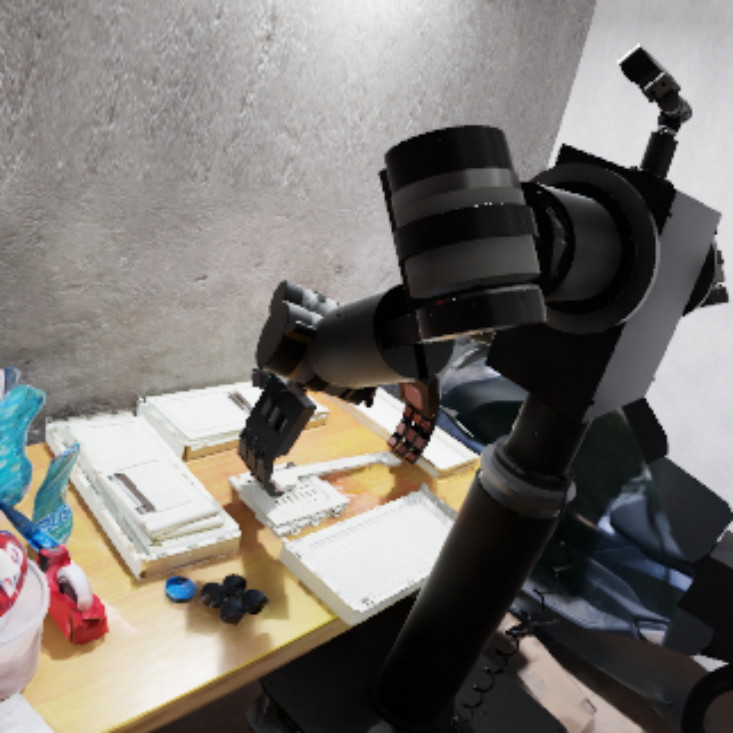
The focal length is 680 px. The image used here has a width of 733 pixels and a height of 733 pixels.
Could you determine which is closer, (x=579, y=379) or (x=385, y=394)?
(x=579, y=379)

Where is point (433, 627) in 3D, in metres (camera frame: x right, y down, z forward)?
(0.133, 0.474, 1.194)

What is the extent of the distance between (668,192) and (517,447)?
47.5 centimetres

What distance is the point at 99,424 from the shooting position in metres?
1.471

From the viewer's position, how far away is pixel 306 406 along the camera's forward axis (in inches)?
50.21

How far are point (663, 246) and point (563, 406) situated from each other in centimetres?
25.7

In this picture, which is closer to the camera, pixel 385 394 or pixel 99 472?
pixel 99 472

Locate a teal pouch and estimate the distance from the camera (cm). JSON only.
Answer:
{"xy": [10, 445], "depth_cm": 116.2}

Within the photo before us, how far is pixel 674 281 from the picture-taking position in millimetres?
945

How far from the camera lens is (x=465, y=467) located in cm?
187.2

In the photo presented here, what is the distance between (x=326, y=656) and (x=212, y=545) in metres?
0.397

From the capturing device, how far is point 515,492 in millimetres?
1058

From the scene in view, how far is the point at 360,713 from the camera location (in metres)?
1.280

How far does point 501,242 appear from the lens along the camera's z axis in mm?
588

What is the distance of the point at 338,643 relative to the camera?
4.749 ft

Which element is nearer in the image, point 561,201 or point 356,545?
point 561,201

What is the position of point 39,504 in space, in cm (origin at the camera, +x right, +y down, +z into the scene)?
(-56.6, 23.2, 107.6)

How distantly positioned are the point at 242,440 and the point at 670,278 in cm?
87.3
